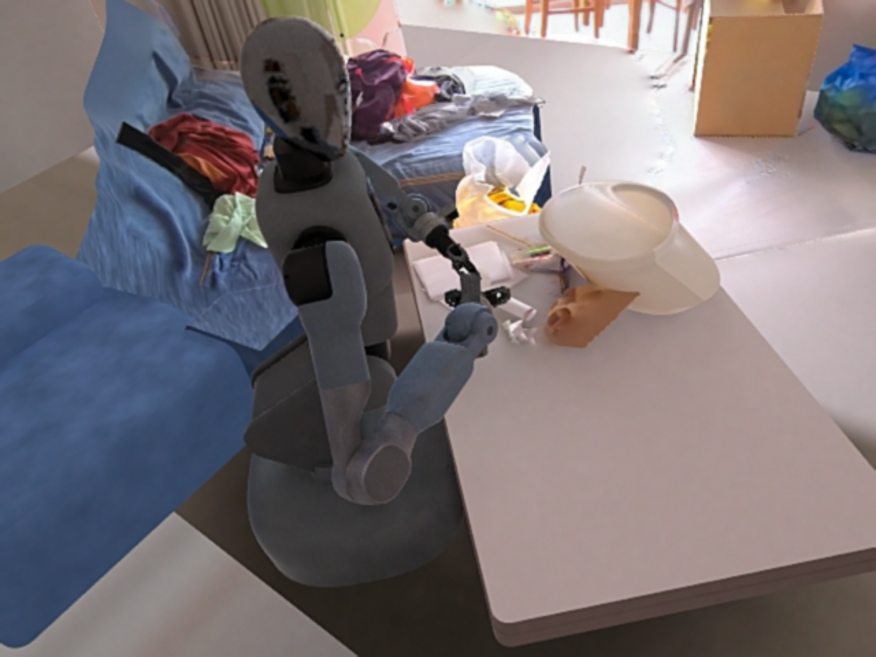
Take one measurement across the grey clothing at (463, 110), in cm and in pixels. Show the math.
Actual span ≈ 63.2 cm
Opposite edges: (383, 131), (526, 94)
Span in the image = √((526 - 383)² + (131 - 94)²) = 148 px
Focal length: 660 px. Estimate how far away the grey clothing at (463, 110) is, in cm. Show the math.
Distance from the camera = focal length × actual span / span in the image = 660 × 63.2 / 148 = 281.8 cm
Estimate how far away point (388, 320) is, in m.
1.365
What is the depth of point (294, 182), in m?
1.163
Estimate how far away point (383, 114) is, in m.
2.681
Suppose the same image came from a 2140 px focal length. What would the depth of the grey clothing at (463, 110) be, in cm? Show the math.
Distance from the camera = focal length × actual span / span in the image = 2140 × 63.2 / 148 = 913.8 cm
